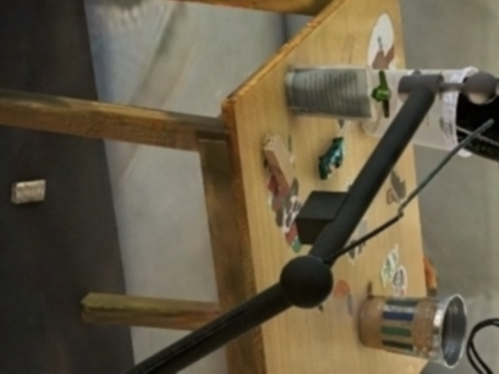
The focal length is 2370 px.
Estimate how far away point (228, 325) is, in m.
2.098
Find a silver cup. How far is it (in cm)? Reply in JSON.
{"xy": [406, 317], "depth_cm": 308.1}
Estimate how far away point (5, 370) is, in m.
3.342
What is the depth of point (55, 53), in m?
3.404
